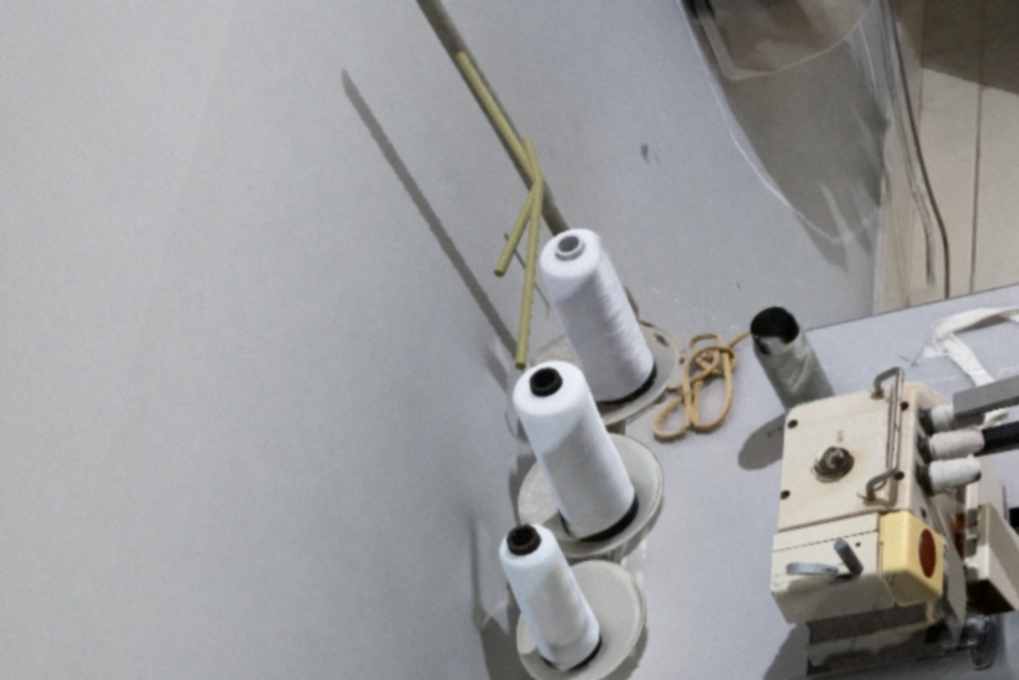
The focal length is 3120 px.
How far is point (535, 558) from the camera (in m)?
2.31
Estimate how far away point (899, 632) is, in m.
2.27
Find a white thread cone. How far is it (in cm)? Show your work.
Location: (608, 497)
Opposite edges: (539, 465), (609, 437)
Span in the image = √((609 - 539)² + (465 - 437)²) = 75 px
Real span ≈ 5.9 cm
Distance from the camera = focal length · real span / span in the image = 3120 · 5.9 / 75 = 245.4 cm
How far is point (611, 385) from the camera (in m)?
2.56
